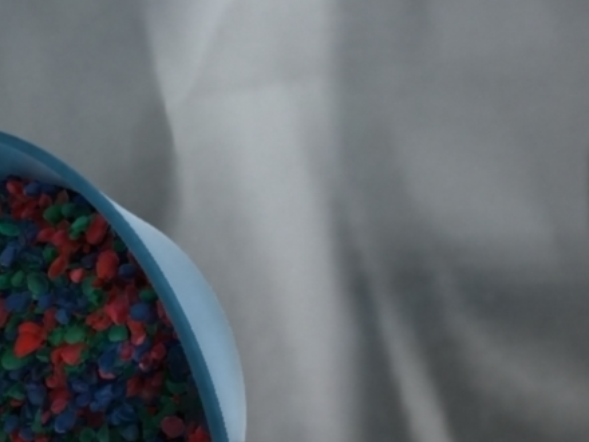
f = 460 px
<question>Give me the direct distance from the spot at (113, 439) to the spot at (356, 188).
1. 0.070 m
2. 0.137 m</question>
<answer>2.</answer>
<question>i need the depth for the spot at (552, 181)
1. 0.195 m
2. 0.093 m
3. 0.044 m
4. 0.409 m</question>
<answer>1.</answer>
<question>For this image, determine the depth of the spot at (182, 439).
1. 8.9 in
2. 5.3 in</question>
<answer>2.</answer>
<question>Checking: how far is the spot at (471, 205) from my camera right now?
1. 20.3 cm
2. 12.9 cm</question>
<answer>1.</answer>
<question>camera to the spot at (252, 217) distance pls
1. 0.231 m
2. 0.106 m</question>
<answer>1.</answer>
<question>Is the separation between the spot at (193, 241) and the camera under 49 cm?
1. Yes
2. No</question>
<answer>1.</answer>
